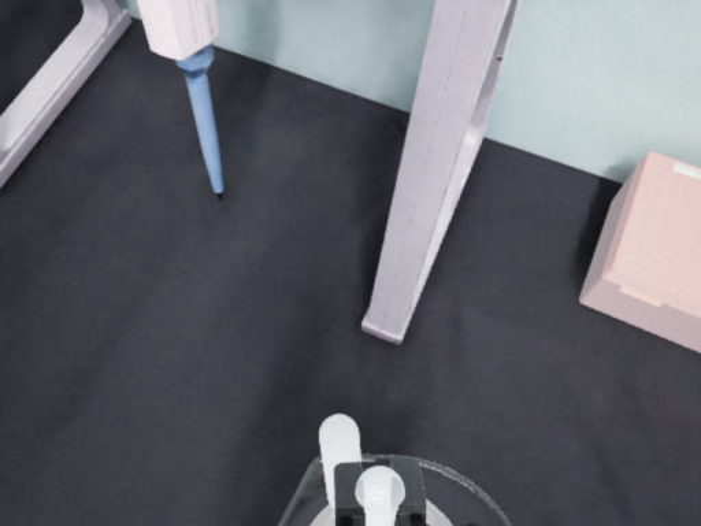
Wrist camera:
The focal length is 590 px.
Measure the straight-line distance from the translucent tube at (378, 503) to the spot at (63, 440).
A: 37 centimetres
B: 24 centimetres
B
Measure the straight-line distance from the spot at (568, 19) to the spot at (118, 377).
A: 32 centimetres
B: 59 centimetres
A
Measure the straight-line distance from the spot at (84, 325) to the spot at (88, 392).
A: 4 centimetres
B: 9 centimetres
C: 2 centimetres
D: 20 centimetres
A
